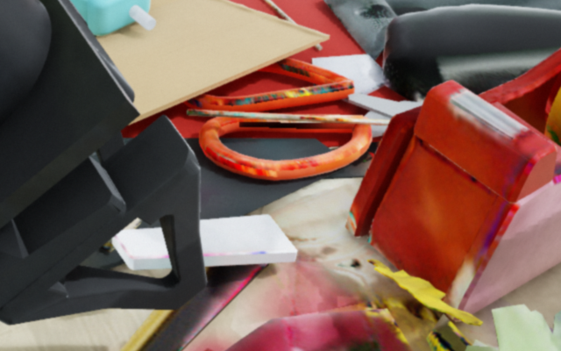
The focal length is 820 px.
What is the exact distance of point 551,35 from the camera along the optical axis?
48.3cm

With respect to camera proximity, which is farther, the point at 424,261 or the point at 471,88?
the point at 471,88

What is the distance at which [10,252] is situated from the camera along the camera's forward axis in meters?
0.197

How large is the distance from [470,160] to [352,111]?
0.135 metres

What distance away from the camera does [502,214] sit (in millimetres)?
302

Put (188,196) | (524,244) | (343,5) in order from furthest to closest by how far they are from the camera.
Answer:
(343,5) → (524,244) → (188,196)

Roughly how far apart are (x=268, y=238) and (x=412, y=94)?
0.152 metres

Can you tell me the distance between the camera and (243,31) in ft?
1.504

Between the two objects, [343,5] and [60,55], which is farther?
[343,5]

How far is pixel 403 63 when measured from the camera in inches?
17.70

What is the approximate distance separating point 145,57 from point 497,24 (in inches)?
8.11

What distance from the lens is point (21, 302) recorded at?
0.202 m

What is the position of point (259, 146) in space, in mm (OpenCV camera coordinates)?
(-11, -14, 396)

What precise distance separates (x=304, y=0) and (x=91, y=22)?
0.489 ft

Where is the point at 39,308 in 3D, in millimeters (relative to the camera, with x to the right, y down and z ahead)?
(-64, 35, 211)

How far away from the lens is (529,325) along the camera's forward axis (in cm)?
22.8

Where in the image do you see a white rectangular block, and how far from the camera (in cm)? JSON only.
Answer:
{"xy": [231, 242], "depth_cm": 31.7}

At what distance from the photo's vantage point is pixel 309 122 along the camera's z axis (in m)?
0.404
